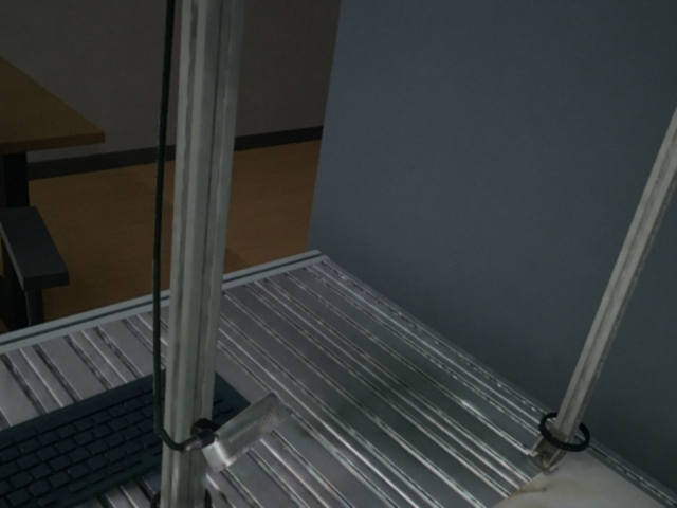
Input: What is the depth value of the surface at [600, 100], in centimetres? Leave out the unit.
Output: 83.1
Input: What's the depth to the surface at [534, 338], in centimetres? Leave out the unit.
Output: 97.3
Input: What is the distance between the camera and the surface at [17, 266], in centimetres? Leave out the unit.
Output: 115.9
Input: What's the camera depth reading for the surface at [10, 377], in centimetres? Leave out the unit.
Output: 83.9
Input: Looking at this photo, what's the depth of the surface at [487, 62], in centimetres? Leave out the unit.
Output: 93.2
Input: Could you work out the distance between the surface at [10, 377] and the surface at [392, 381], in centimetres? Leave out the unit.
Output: 47.0
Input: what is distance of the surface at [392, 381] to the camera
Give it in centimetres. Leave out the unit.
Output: 94.0
